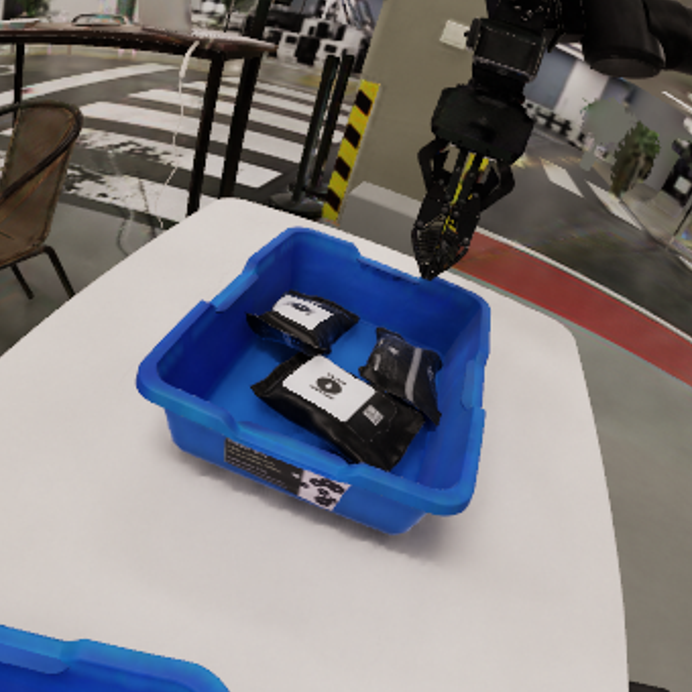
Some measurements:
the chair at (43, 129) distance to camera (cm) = 123.8
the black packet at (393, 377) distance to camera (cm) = 45.6
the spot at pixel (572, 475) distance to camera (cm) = 47.8
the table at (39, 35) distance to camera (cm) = 121.8
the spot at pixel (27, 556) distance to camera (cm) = 26.8
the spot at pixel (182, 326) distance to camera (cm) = 36.9
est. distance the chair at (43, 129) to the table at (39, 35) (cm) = 35.4
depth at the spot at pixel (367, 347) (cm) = 54.8
